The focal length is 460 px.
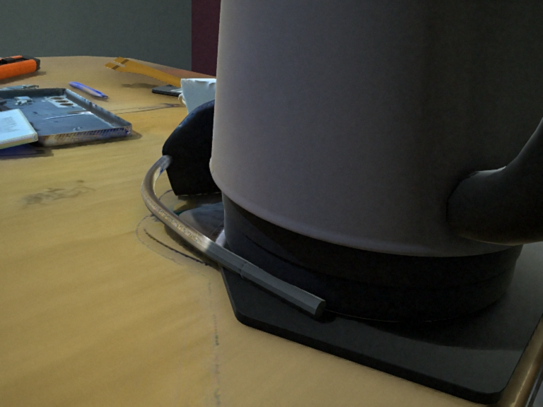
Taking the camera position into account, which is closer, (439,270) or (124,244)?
(439,270)

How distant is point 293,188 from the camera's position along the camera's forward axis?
5.45 inches

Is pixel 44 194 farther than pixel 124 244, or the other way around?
pixel 44 194

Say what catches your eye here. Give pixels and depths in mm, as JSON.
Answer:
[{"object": "grey curved strip", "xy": [174, 222], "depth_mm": 191}, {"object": "orange utility knife", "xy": [8, 71], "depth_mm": 532}]

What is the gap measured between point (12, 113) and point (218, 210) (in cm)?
20.9

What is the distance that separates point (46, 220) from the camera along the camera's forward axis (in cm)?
21.4

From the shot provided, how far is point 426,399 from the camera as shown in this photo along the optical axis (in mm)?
128

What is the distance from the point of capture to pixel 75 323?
0.148 m

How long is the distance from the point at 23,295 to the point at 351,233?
0.114m

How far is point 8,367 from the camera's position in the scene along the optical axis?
0.129m

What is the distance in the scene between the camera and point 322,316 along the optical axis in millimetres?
152

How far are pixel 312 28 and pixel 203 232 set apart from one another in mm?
107

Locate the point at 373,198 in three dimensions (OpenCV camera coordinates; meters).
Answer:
(0.029, -0.001, 0.130)

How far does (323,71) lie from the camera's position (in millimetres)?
125

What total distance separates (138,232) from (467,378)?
0.473 ft

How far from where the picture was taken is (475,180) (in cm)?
12.1

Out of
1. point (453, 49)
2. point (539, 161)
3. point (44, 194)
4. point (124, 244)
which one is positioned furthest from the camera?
point (44, 194)

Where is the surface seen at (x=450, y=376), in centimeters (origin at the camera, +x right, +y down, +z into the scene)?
(5.0, 4.9, 13.0)
